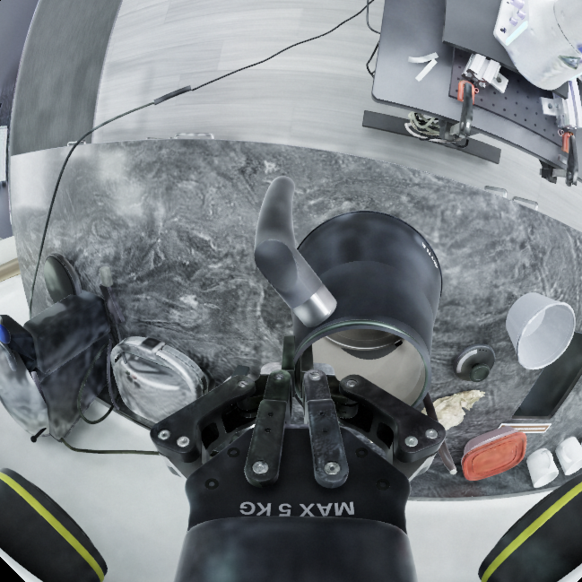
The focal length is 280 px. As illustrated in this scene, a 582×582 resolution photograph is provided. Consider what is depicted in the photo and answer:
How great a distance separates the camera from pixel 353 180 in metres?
0.357

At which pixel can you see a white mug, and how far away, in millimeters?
[563,451], 405 millimeters

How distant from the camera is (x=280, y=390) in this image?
0.424 ft

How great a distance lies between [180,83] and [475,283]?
1536 mm

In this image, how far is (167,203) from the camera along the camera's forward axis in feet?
1.423

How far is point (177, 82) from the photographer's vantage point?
109.7 centimetres

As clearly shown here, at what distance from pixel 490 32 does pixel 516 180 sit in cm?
98.5

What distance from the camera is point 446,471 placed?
524mm

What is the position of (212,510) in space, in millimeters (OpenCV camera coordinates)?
(-27, 75, 73)

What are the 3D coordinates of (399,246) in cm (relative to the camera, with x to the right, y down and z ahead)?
(8.3, -3.4, 20.4)

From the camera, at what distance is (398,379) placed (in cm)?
19.5

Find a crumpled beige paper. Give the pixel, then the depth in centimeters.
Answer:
(447, 412), 42.2 centimeters

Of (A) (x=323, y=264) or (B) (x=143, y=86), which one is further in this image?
(B) (x=143, y=86)

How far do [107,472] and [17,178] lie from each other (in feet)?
2.759

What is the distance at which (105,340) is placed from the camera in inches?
23.00

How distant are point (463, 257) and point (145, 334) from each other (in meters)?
0.632

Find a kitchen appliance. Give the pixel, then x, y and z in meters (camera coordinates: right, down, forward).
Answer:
(48, 413), at (-0.527, 0.272, 0.414)

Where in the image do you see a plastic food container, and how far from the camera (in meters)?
[485, 439], 0.451 meters

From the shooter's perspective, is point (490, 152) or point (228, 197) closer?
point (228, 197)

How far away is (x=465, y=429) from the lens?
48.2 centimetres

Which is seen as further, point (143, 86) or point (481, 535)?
point (143, 86)

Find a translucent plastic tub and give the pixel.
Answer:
(537, 328)
